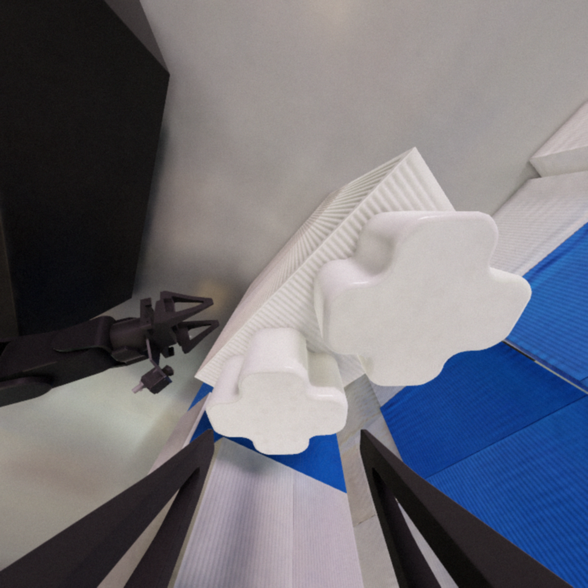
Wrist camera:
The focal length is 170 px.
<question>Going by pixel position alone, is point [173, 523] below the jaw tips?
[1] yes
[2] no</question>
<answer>1</answer>
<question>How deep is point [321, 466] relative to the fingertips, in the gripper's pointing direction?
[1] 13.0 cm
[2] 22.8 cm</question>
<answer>2</answer>
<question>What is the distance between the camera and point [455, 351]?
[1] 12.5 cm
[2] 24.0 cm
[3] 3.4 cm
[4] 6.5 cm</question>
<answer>1</answer>
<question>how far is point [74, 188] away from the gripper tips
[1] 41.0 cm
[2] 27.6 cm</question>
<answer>1</answer>
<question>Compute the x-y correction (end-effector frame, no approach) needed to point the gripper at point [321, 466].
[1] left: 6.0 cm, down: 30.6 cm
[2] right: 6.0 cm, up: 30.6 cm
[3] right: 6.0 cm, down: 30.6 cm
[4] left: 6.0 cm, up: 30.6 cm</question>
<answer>3</answer>
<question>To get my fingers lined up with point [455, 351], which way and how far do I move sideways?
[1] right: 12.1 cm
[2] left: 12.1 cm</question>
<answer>1</answer>
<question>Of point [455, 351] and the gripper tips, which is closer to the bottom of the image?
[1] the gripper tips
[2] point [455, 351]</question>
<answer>1</answer>
